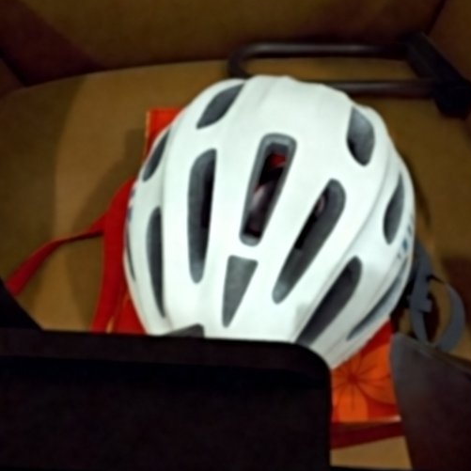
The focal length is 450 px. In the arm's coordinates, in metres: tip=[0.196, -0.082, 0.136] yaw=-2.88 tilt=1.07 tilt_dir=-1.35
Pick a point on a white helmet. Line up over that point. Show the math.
White helmet: pixel (368, 278)
Going straight down, the gripper lands at: (279, 382)
Error right in the image ≈ 0.047 m
Error up in the image ≈ 0.057 m
Image right, in the arm's axes = (cos(yaw), sin(yaw)) = (cos(-2.88), sin(-2.88)) = (-0.966, -0.259)
Image up, in the arm's axes = (-sin(yaw), cos(yaw)) = (0.259, -0.966)
Move = error right × image right + error up × image up = 0.047 × (-0.966, -0.259) + 0.057 × (0.259, -0.966) = (-0.031, -0.067) m
New position = tip + move = (0.196, -0.082) + (-0.031, -0.067) = (0.165, -0.149) m
Distance to move = √((-0.031)² + (-0.067)²) = 0.074 m
Lined up before moving (within 0.02 m)? 0.074 ≥ 0.02, so no
